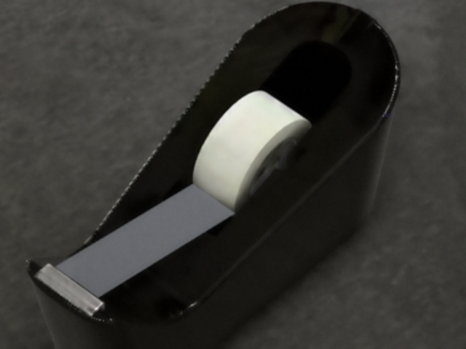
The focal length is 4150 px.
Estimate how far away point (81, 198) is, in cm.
146.8
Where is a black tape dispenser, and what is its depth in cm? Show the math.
Location: (227, 202)
Opposite edges: (165, 136), (307, 272)
Size in the image = sqrt((307 - 165)**2 + (272 - 136)**2) = 197 px
Physical size ~ 7.1 cm
Distance from the camera = focal length * physical size / size in the image = 4150 * 7.1 / 197 = 149.6 cm
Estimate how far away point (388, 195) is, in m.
1.471
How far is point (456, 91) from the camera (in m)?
1.502
